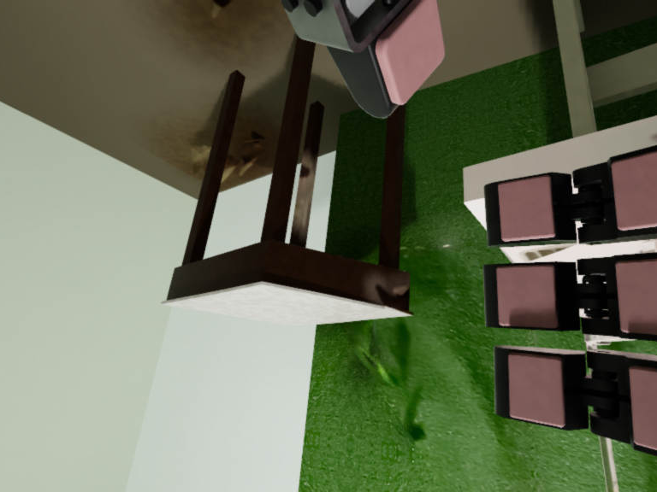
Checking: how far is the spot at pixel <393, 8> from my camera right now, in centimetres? Depth: 9.3 centimetres.
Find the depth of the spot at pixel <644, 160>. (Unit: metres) About 0.120 metres.
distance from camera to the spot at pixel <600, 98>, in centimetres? 67.2 centimetres, roughly.
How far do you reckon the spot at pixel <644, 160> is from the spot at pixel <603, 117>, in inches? My estimate is 39.8 inches.
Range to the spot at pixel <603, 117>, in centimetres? That's 91.0 centimetres.
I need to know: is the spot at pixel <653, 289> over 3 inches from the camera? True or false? true
